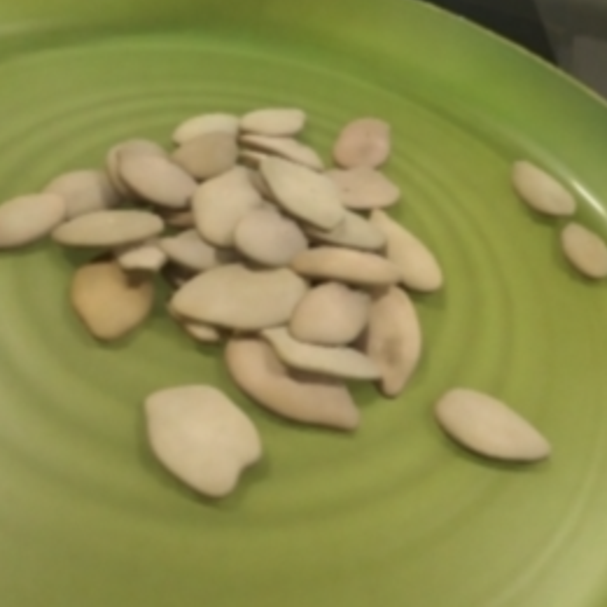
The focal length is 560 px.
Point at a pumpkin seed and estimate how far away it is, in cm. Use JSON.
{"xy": [183, 437], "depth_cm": 7.2}
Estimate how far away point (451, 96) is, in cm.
15.2
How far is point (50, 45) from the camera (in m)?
0.136
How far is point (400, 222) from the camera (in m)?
0.116
